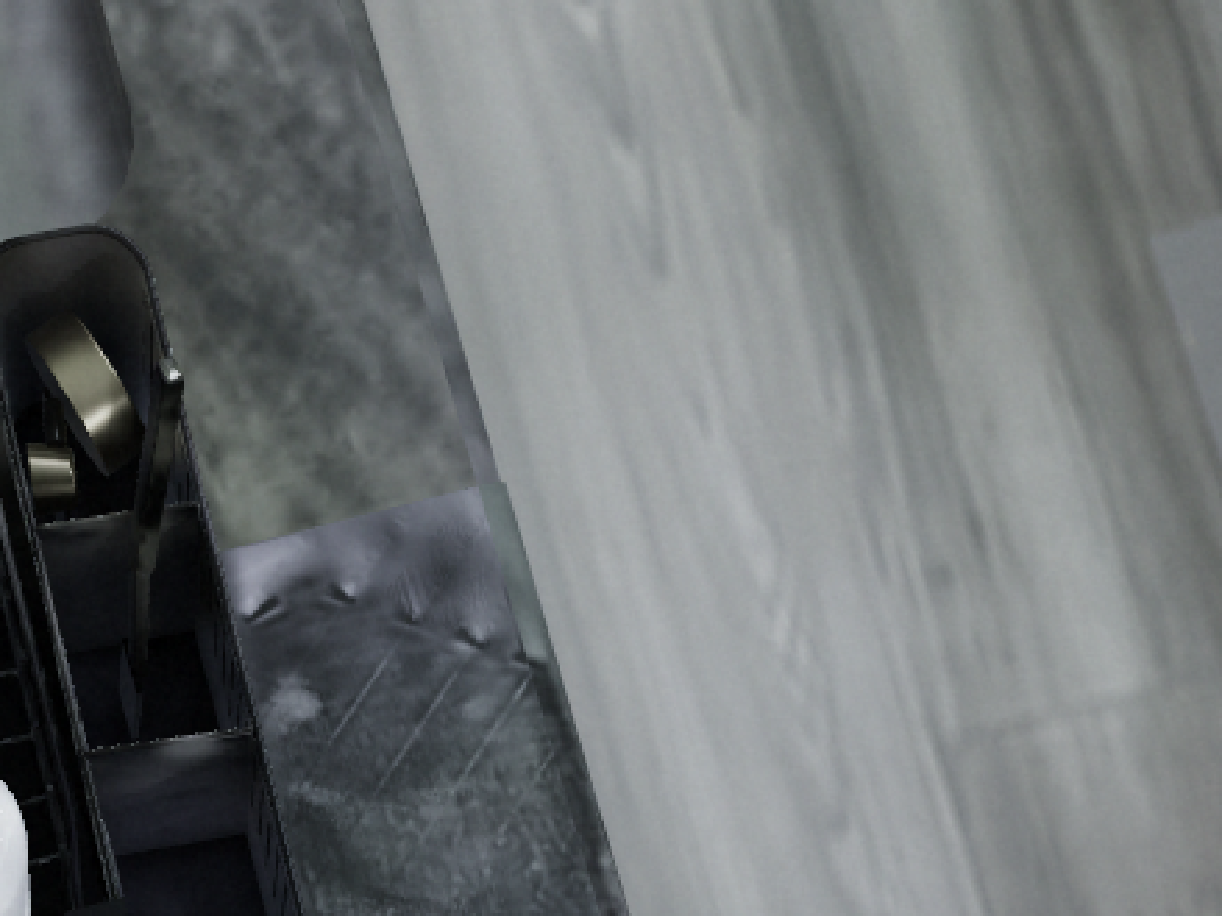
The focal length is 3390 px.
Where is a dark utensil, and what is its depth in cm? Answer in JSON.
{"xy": [135, 644], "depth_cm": 105.1}
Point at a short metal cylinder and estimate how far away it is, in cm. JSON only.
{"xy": [82, 388], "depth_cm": 105.6}
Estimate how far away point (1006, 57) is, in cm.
215.9
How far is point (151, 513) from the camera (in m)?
1.002
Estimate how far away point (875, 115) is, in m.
2.147
